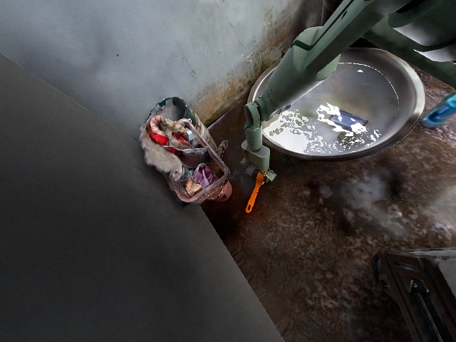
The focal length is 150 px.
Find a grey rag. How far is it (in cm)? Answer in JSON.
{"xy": [154, 149], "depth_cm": 34.1}
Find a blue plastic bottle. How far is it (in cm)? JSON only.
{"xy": [446, 110], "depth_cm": 49.4}
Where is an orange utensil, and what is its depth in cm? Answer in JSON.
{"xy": [260, 182], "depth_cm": 63.6}
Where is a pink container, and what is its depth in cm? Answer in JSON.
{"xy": [225, 196], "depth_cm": 63.9}
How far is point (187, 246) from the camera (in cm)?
29.3
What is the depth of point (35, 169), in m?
0.157
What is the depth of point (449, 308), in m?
0.188
